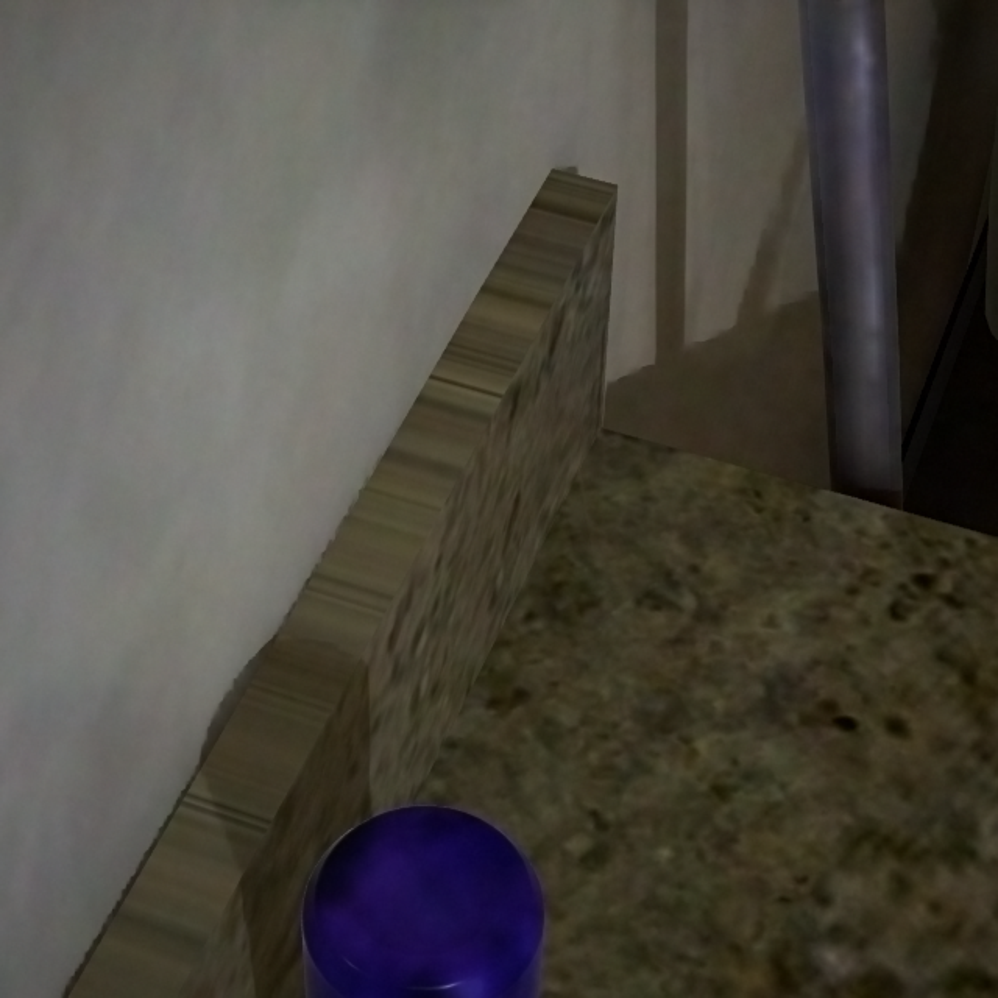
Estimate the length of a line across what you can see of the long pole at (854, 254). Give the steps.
Physical size: about 1.8 cm
Opposite edges: (815, 256), (895, 253)
Size in pixels = sqrt((895 - 815)^2 + (256 - 253)^2) = 80 px
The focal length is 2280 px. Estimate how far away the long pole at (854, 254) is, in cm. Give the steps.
Distance from the camera = focal length * physical size / size in pixels = 2280 * 1.8 / 80 = 51.3 cm
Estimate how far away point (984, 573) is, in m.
0.532
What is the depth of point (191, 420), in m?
0.351
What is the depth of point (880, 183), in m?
0.501
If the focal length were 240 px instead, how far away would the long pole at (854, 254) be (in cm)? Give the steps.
Distance from the camera = focal length * physical size / size in pixels = 240 * 1.8 / 80 = 5.4 cm
